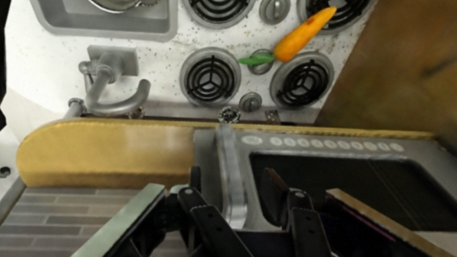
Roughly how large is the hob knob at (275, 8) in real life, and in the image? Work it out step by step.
Real span ≈ 3.5 cm
Opposite edges: (268, 2), (282, 15)
Apparent span = √((282 − 268)² + (15 − 2)²) = 19 px
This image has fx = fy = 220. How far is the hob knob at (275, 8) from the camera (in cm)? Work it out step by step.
Depth = focal length × real span ÷ apparent span = 220 × 3.5 ÷ 19 = 40.5 cm
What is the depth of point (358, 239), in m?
0.106
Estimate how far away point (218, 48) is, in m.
0.431
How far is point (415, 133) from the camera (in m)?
0.282
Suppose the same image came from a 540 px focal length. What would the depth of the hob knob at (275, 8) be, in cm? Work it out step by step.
Depth = focal length × real span ÷ apparent span = 540 × 3.5 ÷ 19 = 99.5 cm
